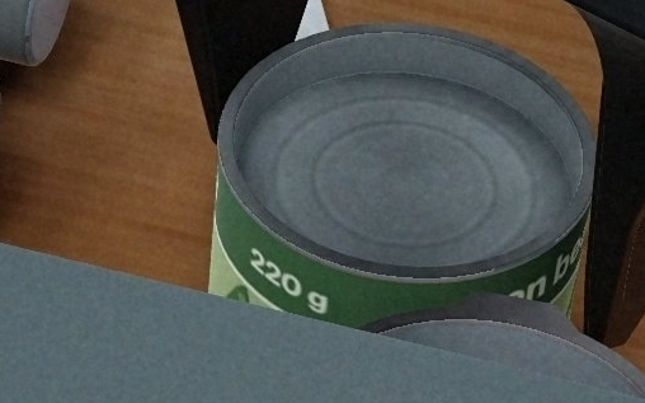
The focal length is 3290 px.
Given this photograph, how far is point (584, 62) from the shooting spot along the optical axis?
650 millimetres

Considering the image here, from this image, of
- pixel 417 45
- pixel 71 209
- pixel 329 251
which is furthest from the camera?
pixel 71 209

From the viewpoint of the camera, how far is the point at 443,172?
0.557m

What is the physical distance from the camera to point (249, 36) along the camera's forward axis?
56.0 cm

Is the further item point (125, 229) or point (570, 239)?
point (125, 229)

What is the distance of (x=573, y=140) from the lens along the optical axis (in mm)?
556

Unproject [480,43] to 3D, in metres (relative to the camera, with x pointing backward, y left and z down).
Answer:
(-0.569, -0.027, -0.027)

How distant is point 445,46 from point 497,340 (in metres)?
0.096

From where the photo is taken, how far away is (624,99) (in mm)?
484

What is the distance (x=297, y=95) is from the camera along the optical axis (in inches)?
22.41

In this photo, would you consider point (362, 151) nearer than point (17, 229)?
Yes

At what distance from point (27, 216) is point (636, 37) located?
0.185 metres

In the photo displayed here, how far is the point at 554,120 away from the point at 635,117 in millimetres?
76

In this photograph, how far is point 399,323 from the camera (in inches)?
19.04

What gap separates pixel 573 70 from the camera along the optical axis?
0.649 meters

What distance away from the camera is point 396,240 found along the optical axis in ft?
1.785

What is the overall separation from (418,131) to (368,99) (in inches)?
0.45

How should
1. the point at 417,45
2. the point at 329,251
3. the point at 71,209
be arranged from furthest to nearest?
1. the point at 71,209
2. the point at 417,45
3. the point at 329,251

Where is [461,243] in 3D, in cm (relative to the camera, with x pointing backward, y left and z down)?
(-54.5, -2.3, 0.7)

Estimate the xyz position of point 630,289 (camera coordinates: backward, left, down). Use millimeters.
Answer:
(-533, -50, 14)

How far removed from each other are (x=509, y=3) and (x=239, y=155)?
122 millimetres

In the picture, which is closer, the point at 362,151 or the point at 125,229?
the point at 362,151
